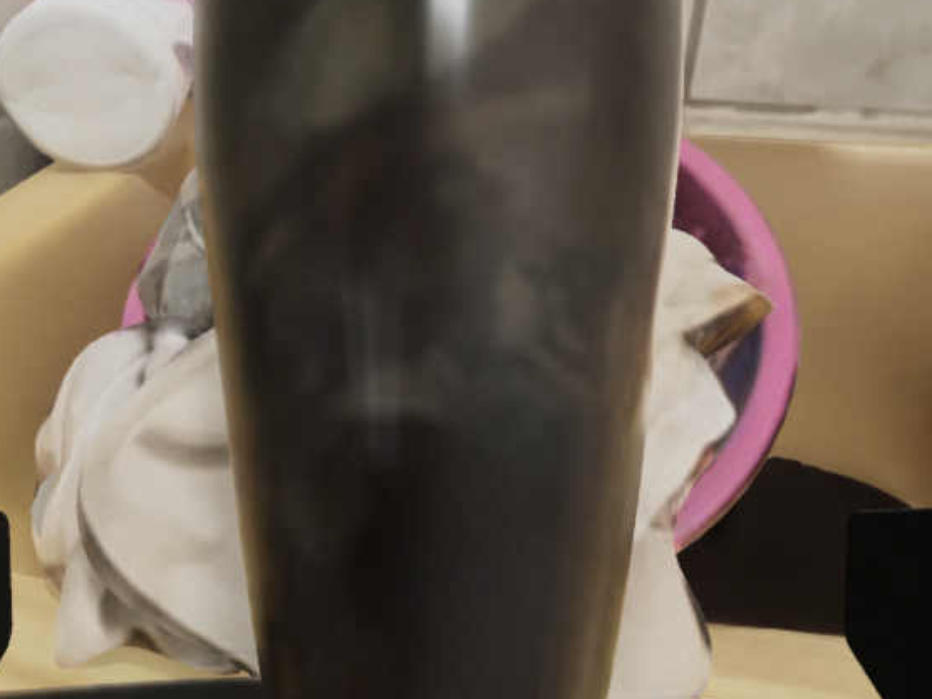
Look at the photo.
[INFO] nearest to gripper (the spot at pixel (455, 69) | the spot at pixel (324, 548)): The spot at pixel (324, 548)
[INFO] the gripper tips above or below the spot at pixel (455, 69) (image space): Below
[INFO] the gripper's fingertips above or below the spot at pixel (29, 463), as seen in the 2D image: Below
